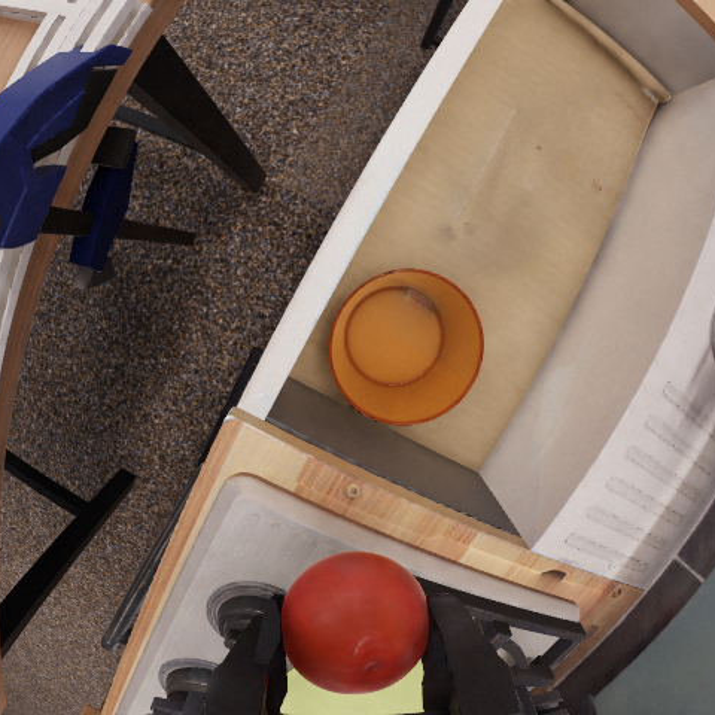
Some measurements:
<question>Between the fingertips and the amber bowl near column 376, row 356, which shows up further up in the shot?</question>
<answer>the amber bowl near column 376, row 356</answer>
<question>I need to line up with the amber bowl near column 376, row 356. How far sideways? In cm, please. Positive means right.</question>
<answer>+1.7</answer>
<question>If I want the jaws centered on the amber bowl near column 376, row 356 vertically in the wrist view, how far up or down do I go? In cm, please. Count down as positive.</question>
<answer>-4.8</answer>
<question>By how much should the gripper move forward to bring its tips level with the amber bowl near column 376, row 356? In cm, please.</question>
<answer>15.8</answer>
